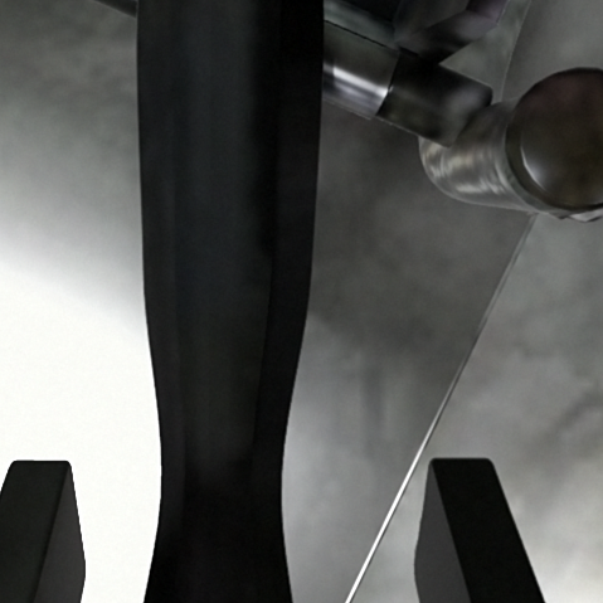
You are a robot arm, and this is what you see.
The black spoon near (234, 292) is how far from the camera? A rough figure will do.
4 inches
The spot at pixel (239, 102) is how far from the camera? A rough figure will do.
4 inches
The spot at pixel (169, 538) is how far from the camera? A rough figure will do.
4 inches
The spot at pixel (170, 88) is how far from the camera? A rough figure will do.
4 inches
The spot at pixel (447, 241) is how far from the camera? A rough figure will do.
7 inches
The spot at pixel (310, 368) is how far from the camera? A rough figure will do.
7 inches
